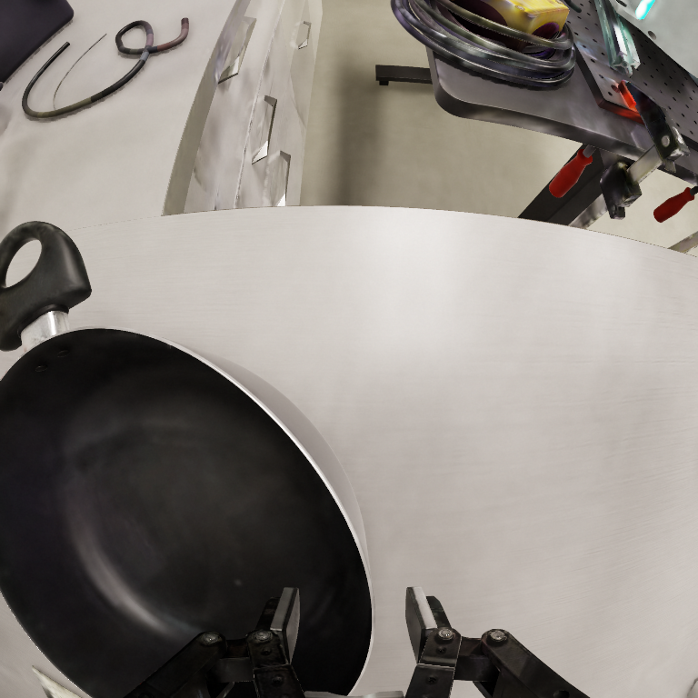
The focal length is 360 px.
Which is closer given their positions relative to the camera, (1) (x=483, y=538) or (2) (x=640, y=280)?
(1) (x=483, y=538)

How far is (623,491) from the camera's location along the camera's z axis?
0.220 metres

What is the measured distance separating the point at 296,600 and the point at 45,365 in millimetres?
174

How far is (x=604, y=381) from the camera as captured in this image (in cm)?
23.1

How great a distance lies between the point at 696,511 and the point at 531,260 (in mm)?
320

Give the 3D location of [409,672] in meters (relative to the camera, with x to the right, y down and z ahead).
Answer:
(0.049, 0.262, 0.205)

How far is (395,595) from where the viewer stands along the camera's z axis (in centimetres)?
21.4

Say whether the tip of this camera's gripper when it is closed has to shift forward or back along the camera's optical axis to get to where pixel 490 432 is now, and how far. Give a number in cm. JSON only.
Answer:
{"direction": "forward", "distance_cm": 8.3}

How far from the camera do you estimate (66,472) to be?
0.207 meters

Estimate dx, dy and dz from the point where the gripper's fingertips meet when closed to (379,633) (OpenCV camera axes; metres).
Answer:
(0.021, 0.093, 0.066)

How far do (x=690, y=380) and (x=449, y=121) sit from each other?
1430 mm

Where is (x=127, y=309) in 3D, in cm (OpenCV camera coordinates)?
(-16.9, -3.0, 23.8)

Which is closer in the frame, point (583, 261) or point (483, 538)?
point (483, 538)

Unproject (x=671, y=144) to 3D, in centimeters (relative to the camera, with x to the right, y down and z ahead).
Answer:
(26.6, -16.8, 17.5)

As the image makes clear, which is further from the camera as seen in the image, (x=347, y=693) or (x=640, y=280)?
(x=640, y=280)

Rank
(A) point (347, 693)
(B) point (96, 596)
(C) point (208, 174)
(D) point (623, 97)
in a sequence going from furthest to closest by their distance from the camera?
(C) point (208, 174) > (D) point (623, 97) > (B) point (96, 596) > (A) point (347, 693)

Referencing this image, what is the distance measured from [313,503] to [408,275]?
0.166 meters

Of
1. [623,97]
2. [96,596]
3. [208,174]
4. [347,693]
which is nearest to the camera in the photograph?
[347,693]

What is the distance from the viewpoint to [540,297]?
238 mm

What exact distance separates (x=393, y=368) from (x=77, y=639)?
304 millimetres

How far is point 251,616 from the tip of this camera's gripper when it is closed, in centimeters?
12.8

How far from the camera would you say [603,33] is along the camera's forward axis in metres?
0.220

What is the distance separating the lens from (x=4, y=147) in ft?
0.869

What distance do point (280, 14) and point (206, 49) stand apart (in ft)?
1.705

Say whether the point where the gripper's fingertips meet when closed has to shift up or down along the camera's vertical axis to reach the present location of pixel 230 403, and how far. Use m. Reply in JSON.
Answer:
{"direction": "up", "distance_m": 0.085}

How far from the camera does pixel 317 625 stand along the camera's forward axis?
0.638ft

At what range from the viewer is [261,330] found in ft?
0.772
